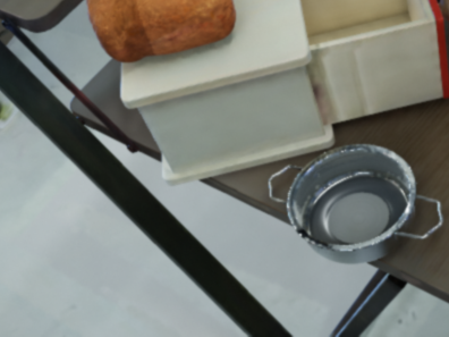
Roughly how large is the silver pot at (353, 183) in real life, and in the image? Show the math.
Physical span ≈ 9.8 cm
Edge pixels: (294, 228), (414, 177)
Span in the image = √((414 − 294)² + (228 − 177)²) = 130 px
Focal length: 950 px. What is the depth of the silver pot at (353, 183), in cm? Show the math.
Depth = focal length × physical span ÷ span in the image = 950 × 9.8 ÷ 130 = 71.6 cm
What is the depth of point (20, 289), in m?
1.691
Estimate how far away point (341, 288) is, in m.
1.527
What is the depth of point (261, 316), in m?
0.969
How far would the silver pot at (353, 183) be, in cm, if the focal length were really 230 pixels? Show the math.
Depth = focal length × physical span ÷ span in the image = 230 × 9.8 ÷ 130 = 17.3 cm
